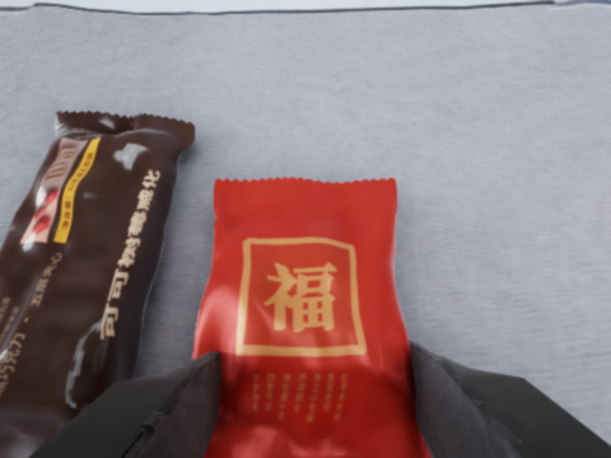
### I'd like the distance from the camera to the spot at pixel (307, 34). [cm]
The spot at pixel (307, 34) sits about 17.5 centimeters away.

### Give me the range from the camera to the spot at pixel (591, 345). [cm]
About 9.4 centimeters from the camera.

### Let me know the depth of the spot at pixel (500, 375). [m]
It's about 0.053 meters away.

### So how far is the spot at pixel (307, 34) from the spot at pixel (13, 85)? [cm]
About 15.0 centimeters, straight-line.

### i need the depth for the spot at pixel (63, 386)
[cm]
Roughly 8.0 centimeters.

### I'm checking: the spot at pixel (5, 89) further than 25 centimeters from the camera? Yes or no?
no

